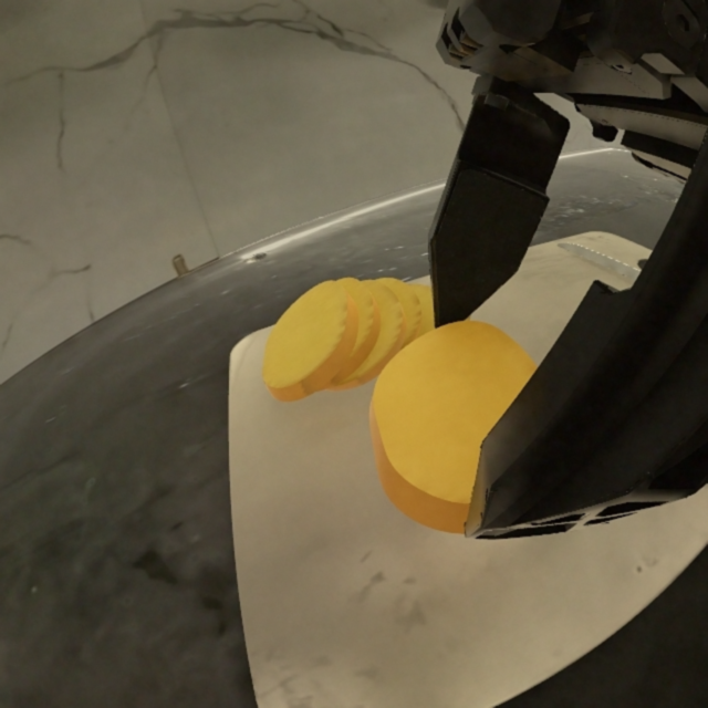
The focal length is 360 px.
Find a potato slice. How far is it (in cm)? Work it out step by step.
Location: (295, 360)
Opposite edges: (266, 387), (353, 299)
Size in pixels = sqrt((353 - 266)^2 + (387 - 299)^2) = 124 px
Actual size: about 5.3 cm
Distance = focal length * actual size / size in pixels = 360 * 5.3 / 124 = 15.4 cm
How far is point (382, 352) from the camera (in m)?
0.14
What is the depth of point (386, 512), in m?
0.10
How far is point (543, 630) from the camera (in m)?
0.06
